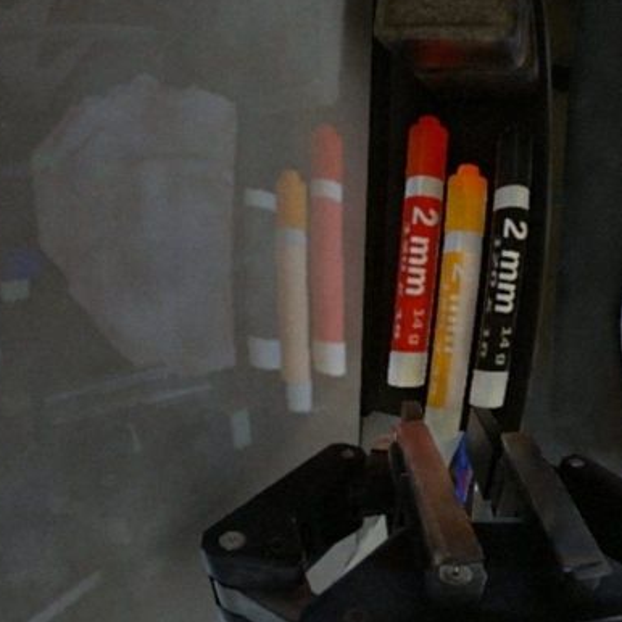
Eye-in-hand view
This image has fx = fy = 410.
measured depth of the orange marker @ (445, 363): 16.8 centimetres
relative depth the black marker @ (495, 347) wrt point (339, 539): 4.7 centimetres
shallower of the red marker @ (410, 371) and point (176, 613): point (176, 613)
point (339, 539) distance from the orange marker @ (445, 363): 9.0 centimetres
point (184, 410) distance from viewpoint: 9.5 centimetres
